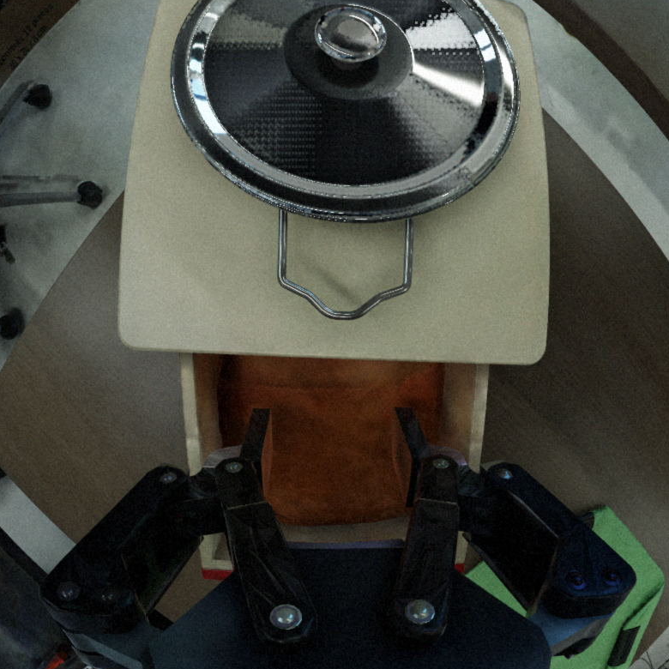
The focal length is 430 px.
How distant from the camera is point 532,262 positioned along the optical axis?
13.7 centimetres

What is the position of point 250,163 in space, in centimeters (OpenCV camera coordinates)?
(-2.1, -4.3, 10.1)

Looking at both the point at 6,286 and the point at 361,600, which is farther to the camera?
the point at 6,286

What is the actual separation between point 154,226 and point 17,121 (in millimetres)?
1278

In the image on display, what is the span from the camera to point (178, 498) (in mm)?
108

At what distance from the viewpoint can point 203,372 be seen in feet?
0.524

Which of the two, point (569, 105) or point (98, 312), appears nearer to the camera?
point (98, 312)

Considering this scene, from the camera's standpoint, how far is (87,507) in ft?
0.793

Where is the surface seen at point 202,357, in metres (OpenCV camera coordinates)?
(-0.050, 0.009, 0.159)

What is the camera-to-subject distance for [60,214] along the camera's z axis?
2.990 ft

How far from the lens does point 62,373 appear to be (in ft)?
0.777

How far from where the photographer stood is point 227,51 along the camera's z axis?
100 millimetres

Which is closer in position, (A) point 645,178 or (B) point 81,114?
(B) point 81,114

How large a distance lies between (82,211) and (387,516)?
1.053 metres

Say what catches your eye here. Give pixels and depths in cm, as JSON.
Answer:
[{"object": "round silver cookware", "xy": [381, 83], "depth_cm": 10.1}, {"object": "silver pot", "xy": [283, 226], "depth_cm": 10.8}]

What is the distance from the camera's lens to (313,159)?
0.104 meters

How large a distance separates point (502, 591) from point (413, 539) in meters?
0.246

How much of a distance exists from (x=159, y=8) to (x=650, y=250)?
335mm
